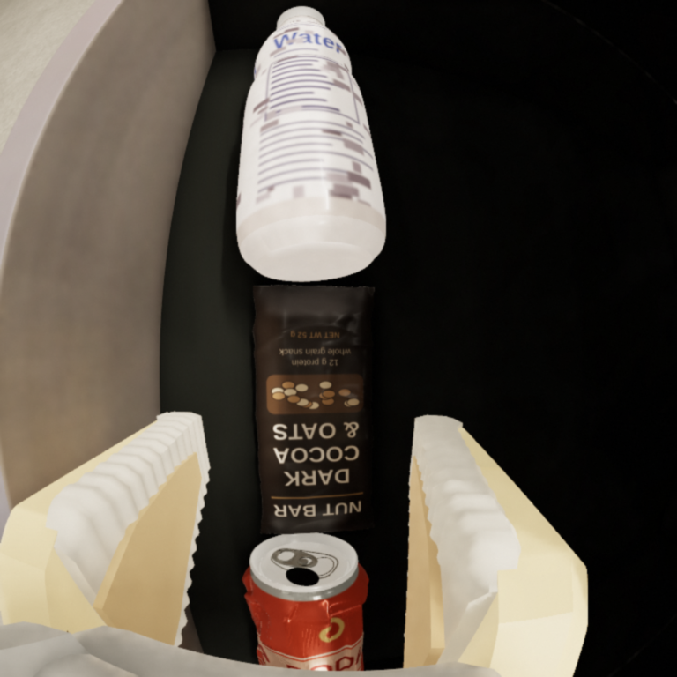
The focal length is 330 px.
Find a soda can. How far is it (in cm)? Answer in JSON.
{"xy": [294, 629], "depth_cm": 10.3}
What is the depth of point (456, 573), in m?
0.04
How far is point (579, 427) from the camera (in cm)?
19.9
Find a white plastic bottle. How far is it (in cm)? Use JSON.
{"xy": [293, 149], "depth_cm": 11.0}
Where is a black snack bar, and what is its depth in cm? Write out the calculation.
Position in the image: (323, 457)
Edge pixels: (255, 409), (371, 409)
Size in the image = 371 - 255 = 116 px
True size ≈ 5.7 cm
Depth = focal length · true size / size in the image = 330 · 5.7 / 116 = 16.2 cm
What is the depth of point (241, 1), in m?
0.13
